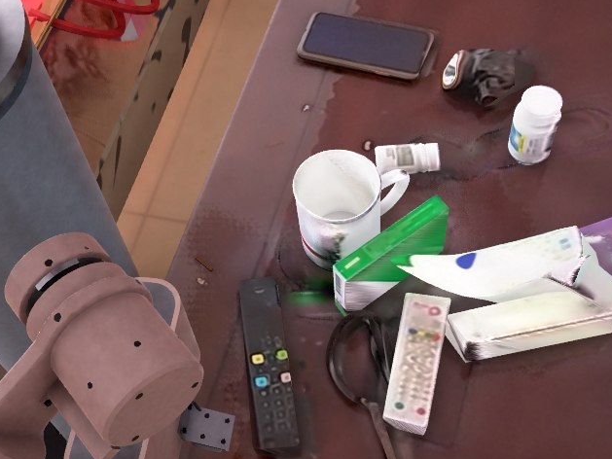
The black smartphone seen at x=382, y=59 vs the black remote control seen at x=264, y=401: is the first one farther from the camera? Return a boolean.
true
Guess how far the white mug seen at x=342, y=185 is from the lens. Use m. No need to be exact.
0.93 metres
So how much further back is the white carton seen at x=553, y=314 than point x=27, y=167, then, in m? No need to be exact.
0.13 metres
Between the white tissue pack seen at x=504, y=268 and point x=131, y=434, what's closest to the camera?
point x=131, y=434
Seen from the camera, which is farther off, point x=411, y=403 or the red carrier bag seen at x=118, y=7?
the red carrier bag seen at x=118, y=7
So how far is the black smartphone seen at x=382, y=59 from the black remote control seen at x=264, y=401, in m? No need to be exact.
0.43 metres
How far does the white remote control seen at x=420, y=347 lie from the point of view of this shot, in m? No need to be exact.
0.85 metres
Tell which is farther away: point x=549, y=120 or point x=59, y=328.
point x=549, y=120
